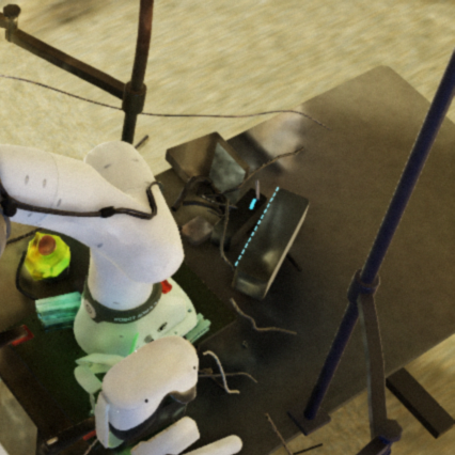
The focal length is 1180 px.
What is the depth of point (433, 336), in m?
2.215
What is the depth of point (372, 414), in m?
1.628
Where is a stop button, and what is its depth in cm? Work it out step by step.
Position in the image: (51, 257)
Endpoints: (43, 280), (53, 235)
Apparent span = sqrt((53 - 43)**2 + (280 - 235)**2) = 46 px
Real span ~ 8.8 cm
Depth = focal length * real span / apparent span = 1180 * 8.8 / 46 = 225.7 cm
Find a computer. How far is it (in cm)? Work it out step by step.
Position in the image: (248, 279)
Endpoints: (252, 234), (287, 252)
Apparent span = sqrt((287 - 252)**2 + (252 - 234)**2) = 39 px
Real span ~ 7.7 cm
Depth = focal length * real span / apparent span = 1180 * 7.7 / 39 = 233.0 cm
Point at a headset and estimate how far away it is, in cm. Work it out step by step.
Position in the image: (147, 403)
Endpoints: (94, 415), (197, 378)
Apparent span = sqrt((197 - 94)**2 + (415 - 378)**2) = 109 px
Real span ~ 17.7 cm
Depth = focal length * real span / apparent span = 1180 * 17.7 / 109 = 191.6 cm
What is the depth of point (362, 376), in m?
2.149
